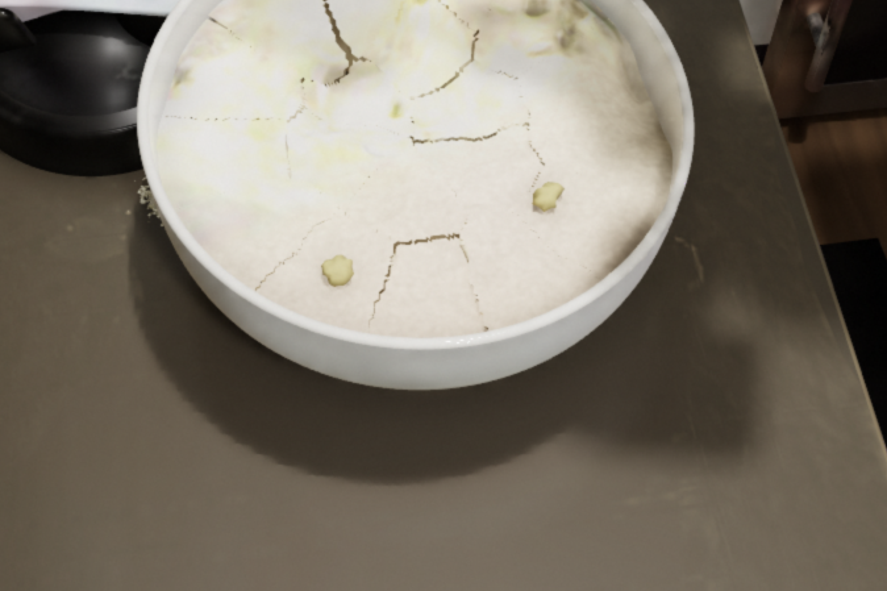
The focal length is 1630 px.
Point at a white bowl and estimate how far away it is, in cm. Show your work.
Pixel: (378, 357)
Opposite edges: (138, 144), (693, 144)
Apparent size = 693 - 138 = 555 px
Actual size ≈ 16.5 cm
Depth = focal length × actual size / apparent size = 1630 × 16.5 / 555 = 48.5 cm
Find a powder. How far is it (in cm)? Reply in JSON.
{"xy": [217, 149], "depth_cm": 48.4}
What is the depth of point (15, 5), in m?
0.521
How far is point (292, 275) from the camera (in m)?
0.463
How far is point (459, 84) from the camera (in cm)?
51.5
